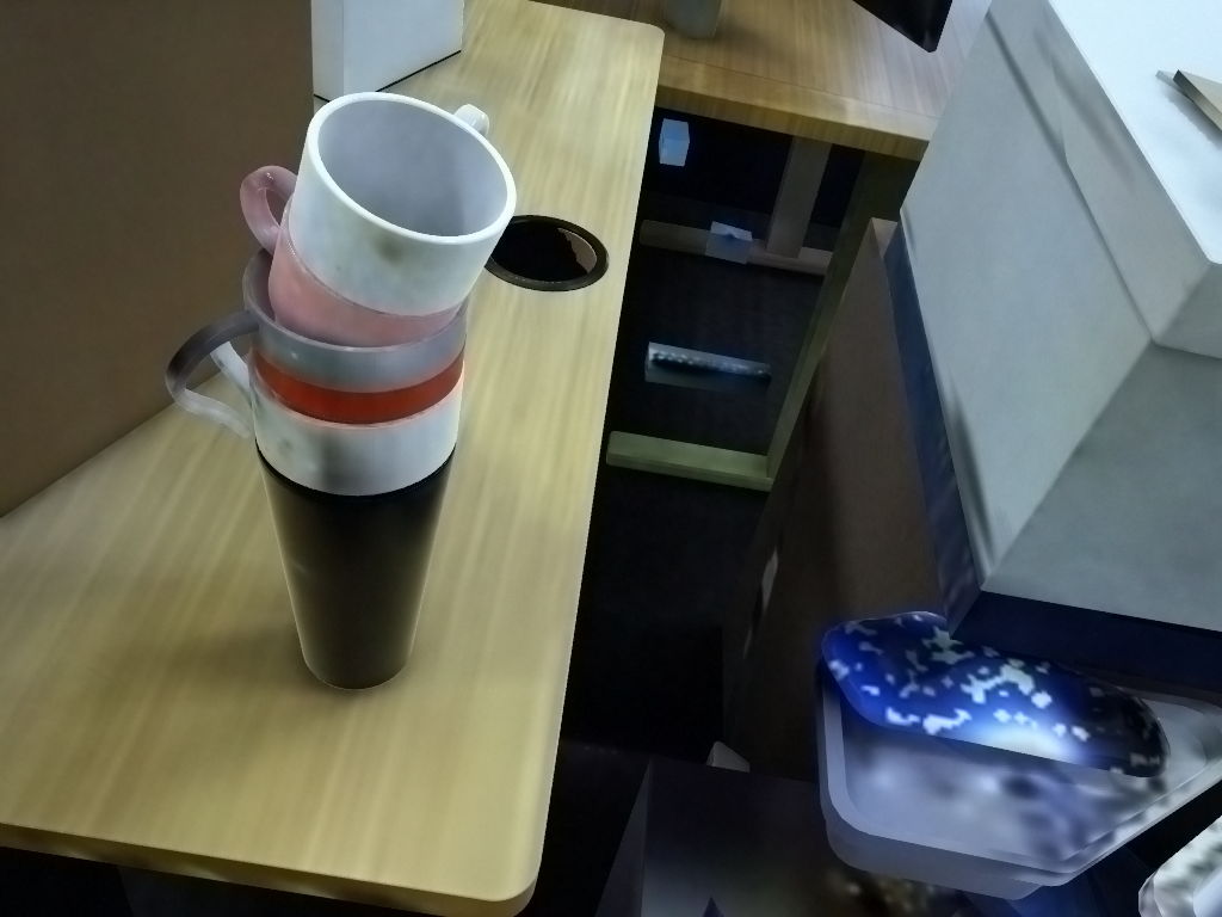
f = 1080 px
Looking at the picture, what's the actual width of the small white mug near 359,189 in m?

0.061 m

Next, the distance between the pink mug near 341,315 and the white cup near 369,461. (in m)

About 0.059 m, straight-line.

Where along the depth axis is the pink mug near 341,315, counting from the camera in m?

About 0.327 m.

